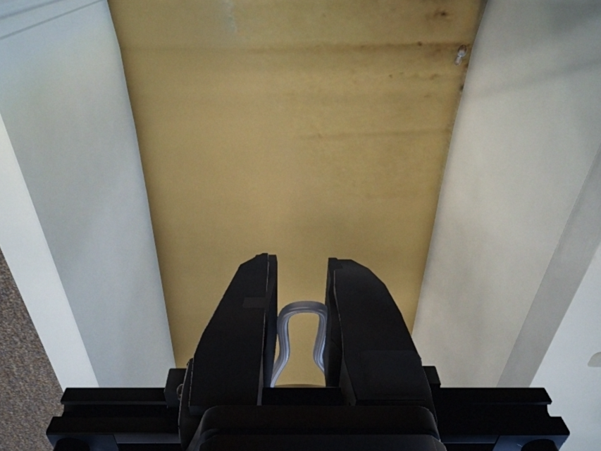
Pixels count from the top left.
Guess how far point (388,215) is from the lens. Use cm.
22.9

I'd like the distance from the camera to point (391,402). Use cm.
7.7

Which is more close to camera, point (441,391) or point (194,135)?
point (441,391)

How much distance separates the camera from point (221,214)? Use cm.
22.4

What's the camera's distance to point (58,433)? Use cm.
8.0

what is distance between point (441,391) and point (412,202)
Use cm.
14.6

